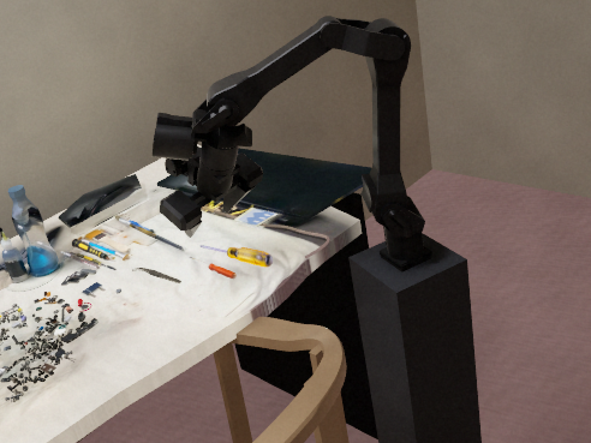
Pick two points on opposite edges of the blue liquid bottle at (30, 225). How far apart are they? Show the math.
Physical span ≈ 16.1 cm
Edge pixels: (20, 196), (46, 272)
Apparent span = √((46 − 20)² + (272 − 196)²) = 80 px
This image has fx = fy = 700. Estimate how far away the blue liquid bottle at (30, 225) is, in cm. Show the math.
Depth = focal length × physical span / apparent span = 700 × 16.1 / 80 = 140.9 cm
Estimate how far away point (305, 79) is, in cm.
241.3
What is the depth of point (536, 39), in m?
2.507
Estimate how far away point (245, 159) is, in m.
1.193
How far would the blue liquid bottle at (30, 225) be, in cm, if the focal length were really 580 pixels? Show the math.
Depth = focal length × physical span / apparent span = 580 × 16.1 / 80 = 116.7 cm
